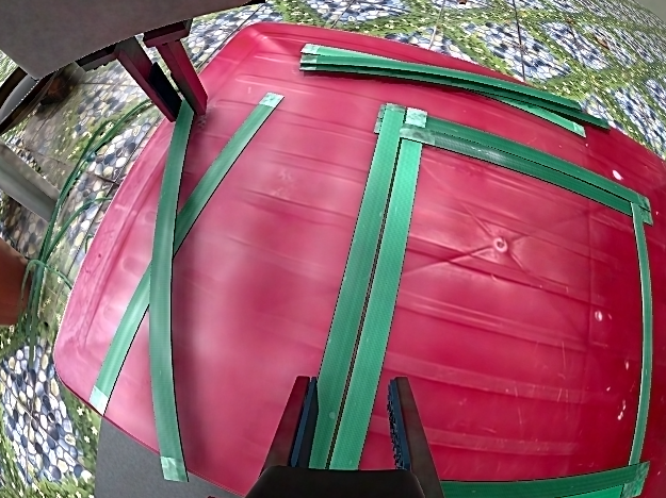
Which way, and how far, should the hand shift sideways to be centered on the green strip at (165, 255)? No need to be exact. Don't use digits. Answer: eleven centimetres left
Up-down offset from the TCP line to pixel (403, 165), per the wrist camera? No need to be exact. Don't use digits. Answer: eleven centimetres up
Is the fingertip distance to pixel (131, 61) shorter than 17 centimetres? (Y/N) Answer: N
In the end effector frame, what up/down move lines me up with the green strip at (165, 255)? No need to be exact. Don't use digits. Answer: six centimetres up
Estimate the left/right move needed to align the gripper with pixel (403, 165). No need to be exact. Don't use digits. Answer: three centimetres right
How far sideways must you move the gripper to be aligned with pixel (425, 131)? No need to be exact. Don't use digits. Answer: five centimetres right
